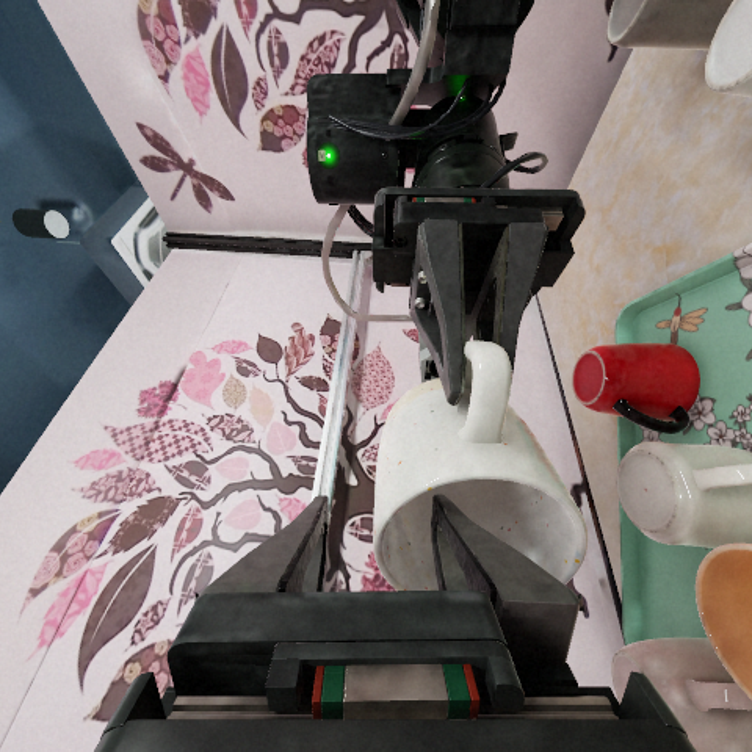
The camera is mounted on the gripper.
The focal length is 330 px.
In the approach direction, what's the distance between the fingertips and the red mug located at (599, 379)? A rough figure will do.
0.22 meters
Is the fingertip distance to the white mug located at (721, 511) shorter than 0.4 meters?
yes
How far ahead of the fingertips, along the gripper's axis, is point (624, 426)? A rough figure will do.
0.26 meters
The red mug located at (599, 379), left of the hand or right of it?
right
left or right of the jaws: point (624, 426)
right
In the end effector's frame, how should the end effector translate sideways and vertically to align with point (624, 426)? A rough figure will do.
0.32 meters right, 0.08 meters down
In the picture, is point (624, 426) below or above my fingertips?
above
